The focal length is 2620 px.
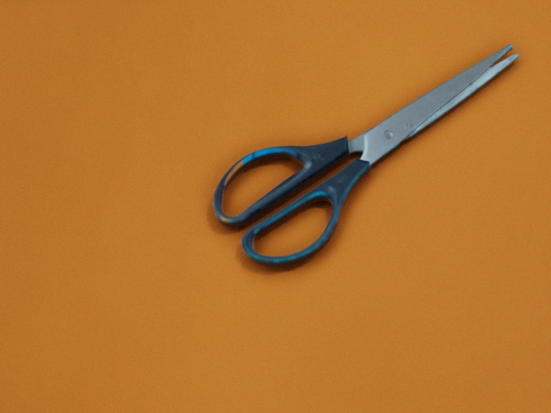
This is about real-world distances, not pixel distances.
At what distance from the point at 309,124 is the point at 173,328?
0.121m

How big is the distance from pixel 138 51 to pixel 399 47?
13.0 cm

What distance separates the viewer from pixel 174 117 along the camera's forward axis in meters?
1.288

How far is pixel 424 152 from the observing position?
49.83 inches

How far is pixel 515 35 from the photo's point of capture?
4.207ft

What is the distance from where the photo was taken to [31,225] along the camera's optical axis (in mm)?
1276

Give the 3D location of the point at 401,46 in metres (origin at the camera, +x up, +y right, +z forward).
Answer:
(0.079, 0.062, 1.287)

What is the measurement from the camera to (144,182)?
1.277m

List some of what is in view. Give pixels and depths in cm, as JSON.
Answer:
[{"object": "black handled scissors", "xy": [458, 84], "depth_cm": 127.0}]

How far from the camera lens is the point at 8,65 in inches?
51.54

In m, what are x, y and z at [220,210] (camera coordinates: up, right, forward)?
(-0.002, -0.027, 1.257)

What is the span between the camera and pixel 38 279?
126.6 cm

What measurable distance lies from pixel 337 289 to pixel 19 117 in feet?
0.606

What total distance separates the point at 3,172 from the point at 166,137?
82 millimetres

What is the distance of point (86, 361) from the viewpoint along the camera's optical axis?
49.13 inches
